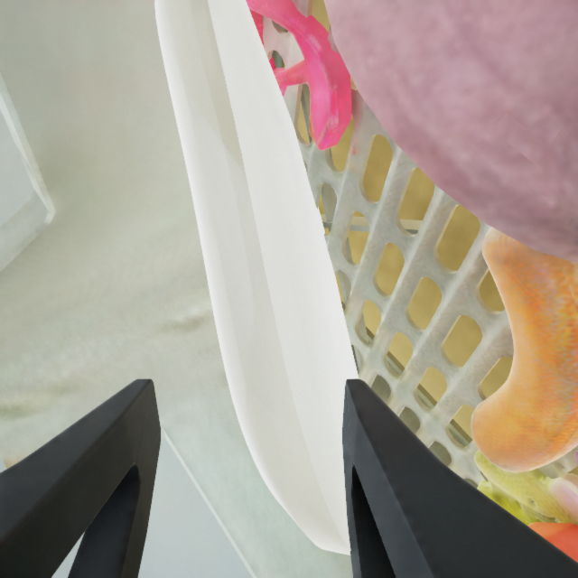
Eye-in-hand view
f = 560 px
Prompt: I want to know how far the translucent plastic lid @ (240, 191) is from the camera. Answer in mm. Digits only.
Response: 78

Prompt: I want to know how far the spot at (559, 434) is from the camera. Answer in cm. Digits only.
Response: 11.8

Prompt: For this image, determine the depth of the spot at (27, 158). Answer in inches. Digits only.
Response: 6.5

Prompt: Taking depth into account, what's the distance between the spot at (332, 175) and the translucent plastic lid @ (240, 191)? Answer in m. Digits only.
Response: 0.093

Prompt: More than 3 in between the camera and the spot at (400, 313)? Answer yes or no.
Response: Yes.

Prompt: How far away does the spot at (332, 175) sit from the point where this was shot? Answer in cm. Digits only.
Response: 16.7

